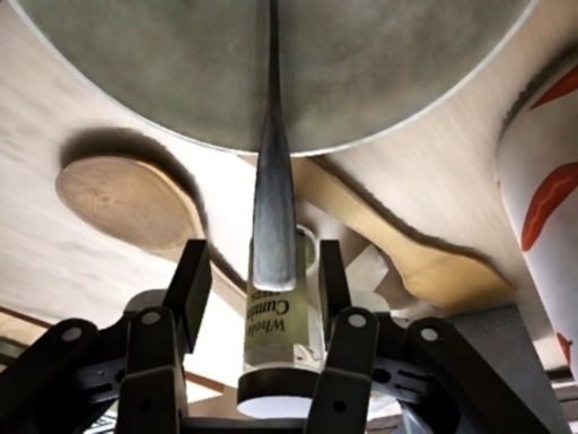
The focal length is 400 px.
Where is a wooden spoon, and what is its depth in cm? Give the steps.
Location: (101, 184)
Edges: (61, 171), (203, 228)
Span in the image = √((203 − 61)² + (228 − 171)²) = 153 px
Physical span ≈ 8.4 cm
Distance = focal length × physical span / span in the image = 400 × 8.4 / 153 = 22.0 cm
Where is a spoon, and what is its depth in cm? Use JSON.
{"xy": [283, 268], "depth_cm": 17.0}
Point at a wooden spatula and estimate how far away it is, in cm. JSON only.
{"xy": [460, 275], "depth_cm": 30.7}
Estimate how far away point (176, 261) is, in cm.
28.4
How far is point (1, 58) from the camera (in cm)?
17.7
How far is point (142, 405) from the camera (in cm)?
8.5
